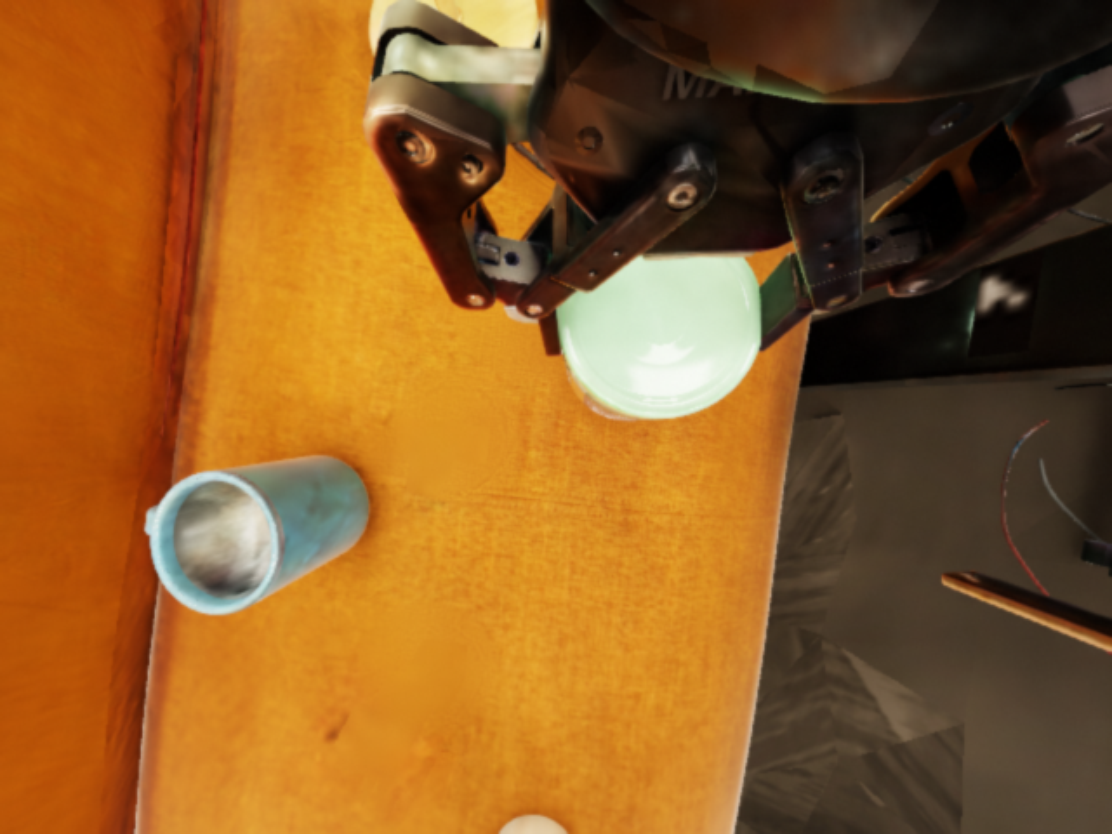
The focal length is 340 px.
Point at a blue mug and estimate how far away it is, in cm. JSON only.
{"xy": [251, 542], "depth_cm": 24.3}
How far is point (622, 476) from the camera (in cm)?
26.4
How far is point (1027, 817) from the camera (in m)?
0.725
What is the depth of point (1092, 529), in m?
0.705
